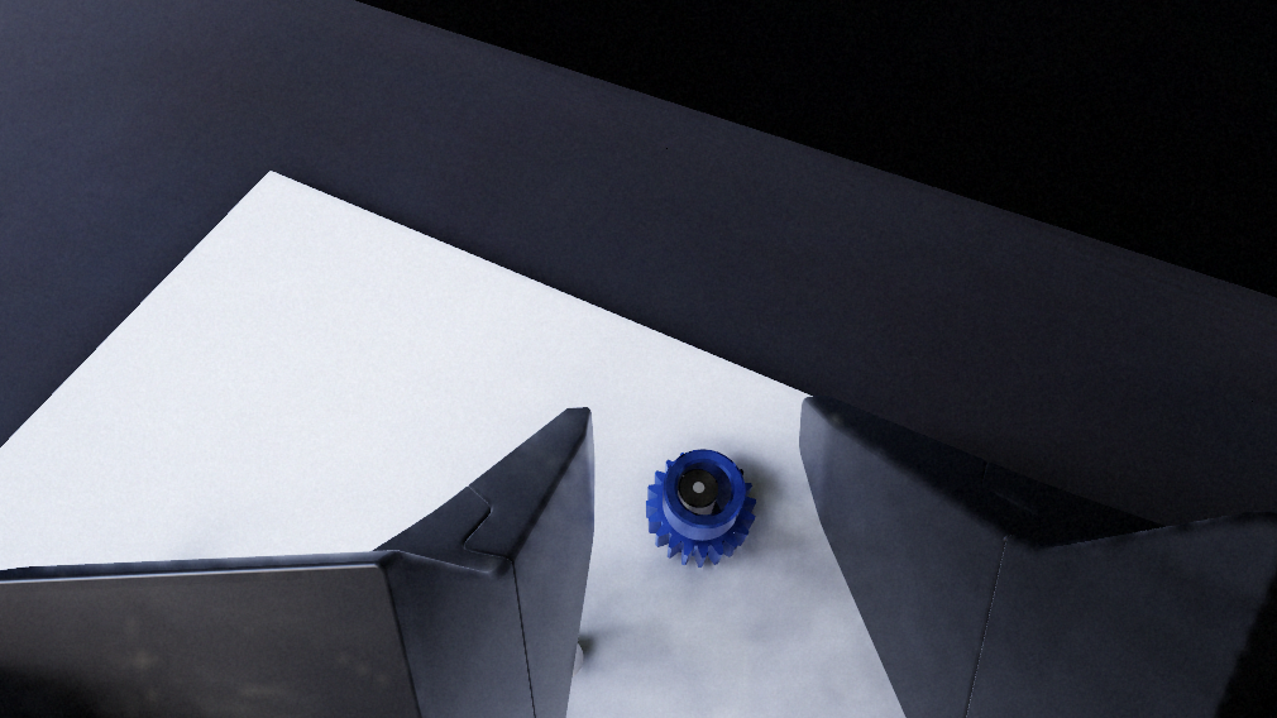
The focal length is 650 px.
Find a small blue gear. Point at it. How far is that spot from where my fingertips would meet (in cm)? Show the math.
Where the fingertips would meet: pixel (696, 432), depth ≈ 11.2 cm
Small blue gear: pixel (726, 531), depth ≈ 13.0 cm
Ahead = object depth − fingertip depth = 13.0 − 11.2 = 1.8 cm
Right of the fingertips ≈ 0.8 cm
Down from the fingertips ≈ 2.1 cm
Total distance = √(ahead² + right² + down²) = √(1.8² + 0.8² + 2.1²) = 2.9 cm
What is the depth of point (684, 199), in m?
0.191
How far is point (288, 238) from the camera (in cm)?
18.1
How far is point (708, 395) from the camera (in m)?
0.155
